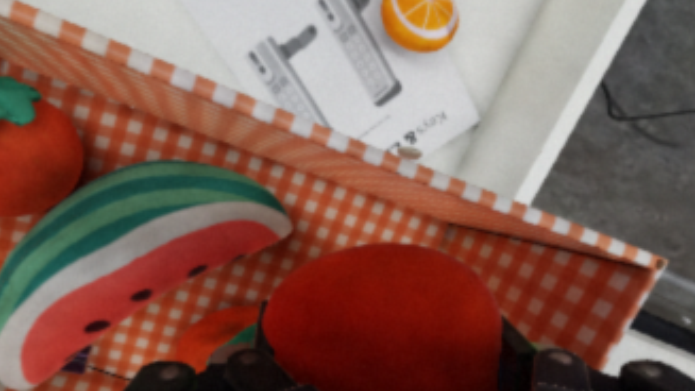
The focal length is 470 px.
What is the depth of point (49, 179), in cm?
17.1
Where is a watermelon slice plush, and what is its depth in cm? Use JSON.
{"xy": [107, 275], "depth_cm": 16.5}
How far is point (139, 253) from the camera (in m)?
0.166
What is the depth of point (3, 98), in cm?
15.8
